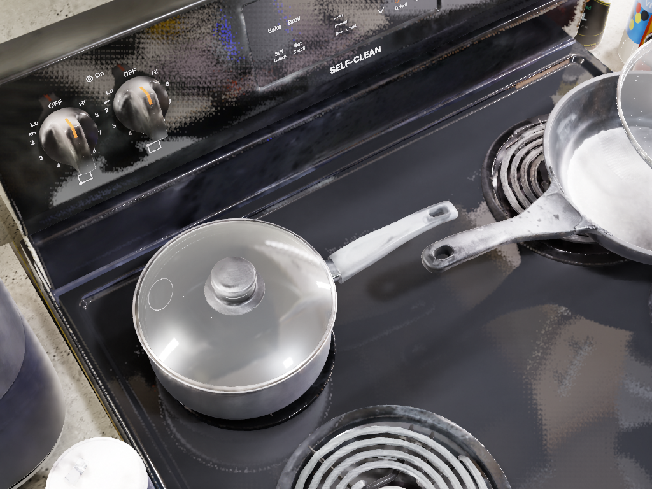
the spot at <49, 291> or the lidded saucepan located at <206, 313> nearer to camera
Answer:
lidded saucepan located at <206, 313>
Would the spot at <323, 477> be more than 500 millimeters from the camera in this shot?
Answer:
Yes.
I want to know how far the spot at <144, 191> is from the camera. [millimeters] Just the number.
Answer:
933
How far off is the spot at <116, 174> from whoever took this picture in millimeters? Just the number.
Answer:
867
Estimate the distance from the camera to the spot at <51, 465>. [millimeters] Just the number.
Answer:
915
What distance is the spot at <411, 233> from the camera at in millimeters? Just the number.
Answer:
902
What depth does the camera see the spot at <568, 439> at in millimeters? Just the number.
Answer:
888
